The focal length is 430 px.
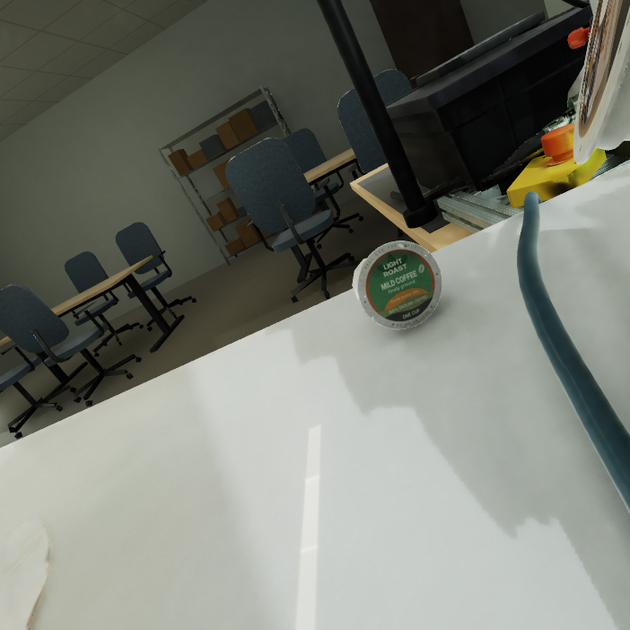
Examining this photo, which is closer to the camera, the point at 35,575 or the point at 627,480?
the point at 627,480

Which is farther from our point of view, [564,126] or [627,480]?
[564,126]

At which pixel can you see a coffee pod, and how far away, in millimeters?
(390, 282), 242 millimeters

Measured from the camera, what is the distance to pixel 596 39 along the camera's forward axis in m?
0.07

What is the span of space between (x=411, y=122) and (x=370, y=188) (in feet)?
1.78

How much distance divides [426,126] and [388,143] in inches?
2.73

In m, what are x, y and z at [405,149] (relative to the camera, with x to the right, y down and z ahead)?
(0.203, -0.371, 0.951)

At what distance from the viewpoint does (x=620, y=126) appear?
58mm

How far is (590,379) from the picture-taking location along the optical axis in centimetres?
11.6

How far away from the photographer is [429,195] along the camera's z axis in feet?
2.56

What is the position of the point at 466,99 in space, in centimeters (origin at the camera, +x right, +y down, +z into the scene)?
(21.1, -30.0, 58.6)

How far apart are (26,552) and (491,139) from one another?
68.0 centimetres

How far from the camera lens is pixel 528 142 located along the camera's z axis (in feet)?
1.95

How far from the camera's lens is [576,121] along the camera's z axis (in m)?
0.08

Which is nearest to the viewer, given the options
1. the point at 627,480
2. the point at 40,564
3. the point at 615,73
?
the point at 615,73

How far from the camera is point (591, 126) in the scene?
0.06 metres

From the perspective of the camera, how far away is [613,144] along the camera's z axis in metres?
0.06

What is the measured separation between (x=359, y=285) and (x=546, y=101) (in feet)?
1.86
